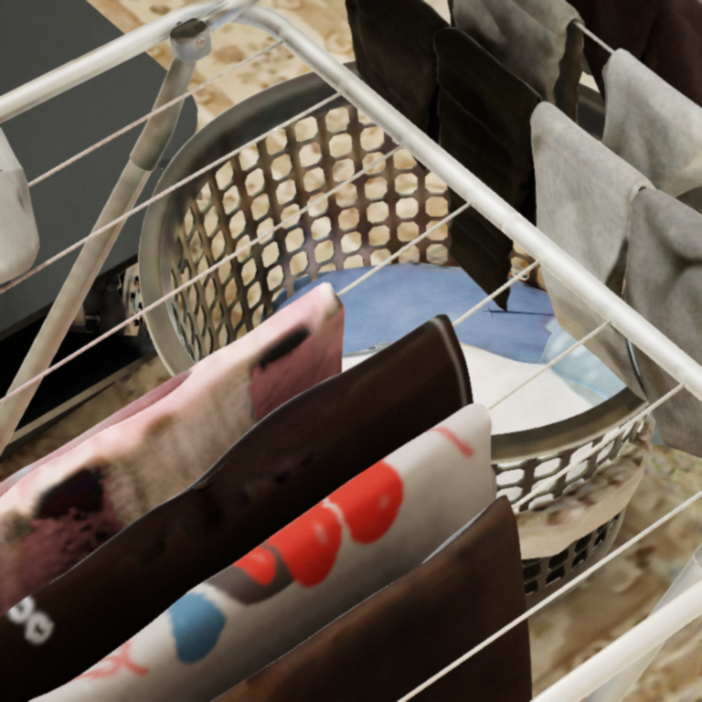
(1) Given 1 m, is the metal drying rack near <190, 40> nearer the camera than that?
Solution: No.
(2) Is it the case that the spot at <176, 502> lies farther from the camera than the black laundry basket near <162, 238>?
Solution: No.
(3) how far away is the spot at <549, 344> from the camera in this shot
I need it in meters.
Solution: 2.29
(4) How far does the spot at <382, 106> lie from the point of view of this shot (meters)?
Solution: 1.62
(5) What's the camera's distance to the spot at <115, 337> (meters)?
Solution: 2.33
(6) Depth reading at the spot at <398, 51> (meters)?
Solution: 1.68
(7) From the camera, how far is the spot at <86, 199> (meters)?
Solution: 2.27
(8) Report the depth value at the spot at <551, 46>. I need it in meters.
Solution: 1.66
